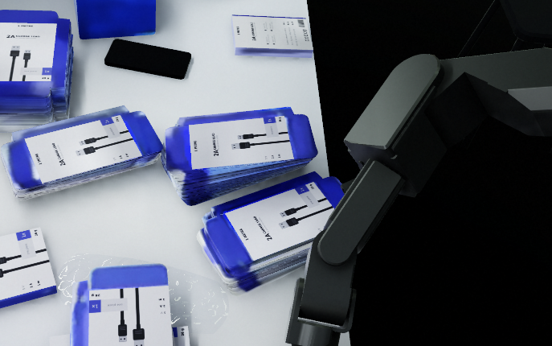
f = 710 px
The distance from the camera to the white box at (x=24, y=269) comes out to 96.6 cm.
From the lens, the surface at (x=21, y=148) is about 107.3 cm away.
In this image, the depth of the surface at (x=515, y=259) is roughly 208.2 cm.
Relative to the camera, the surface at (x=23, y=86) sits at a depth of 111.7 cm.
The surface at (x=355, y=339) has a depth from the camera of 183.2 cm.
